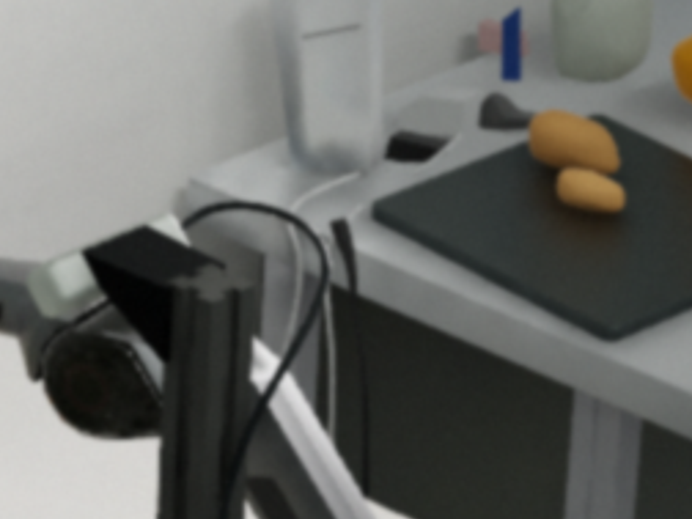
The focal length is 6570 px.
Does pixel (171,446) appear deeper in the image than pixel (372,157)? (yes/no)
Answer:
No
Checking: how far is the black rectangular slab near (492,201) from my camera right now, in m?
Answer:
4.54
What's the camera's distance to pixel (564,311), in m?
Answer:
4.39
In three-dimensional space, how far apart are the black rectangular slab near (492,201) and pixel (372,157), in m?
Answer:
0.10
